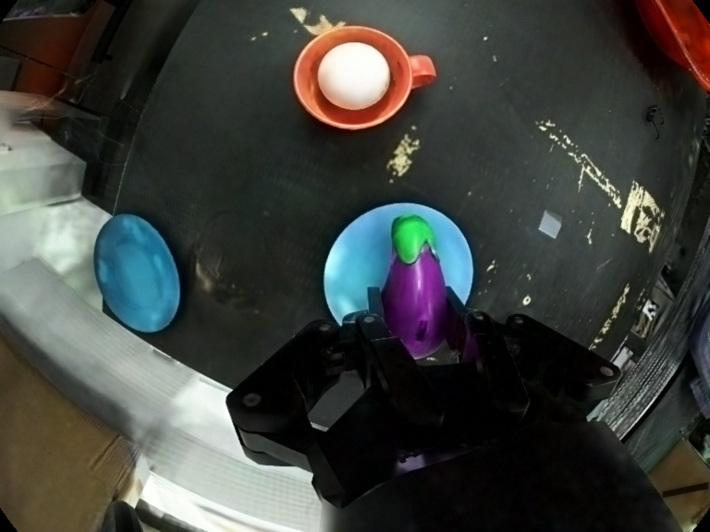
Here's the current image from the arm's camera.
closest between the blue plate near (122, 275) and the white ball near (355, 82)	the white ball
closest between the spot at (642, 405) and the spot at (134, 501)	the spot at (642, 405)
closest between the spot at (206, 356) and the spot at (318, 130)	the spot at (318, 130)
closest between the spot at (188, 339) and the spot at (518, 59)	the spot at (518, 59)
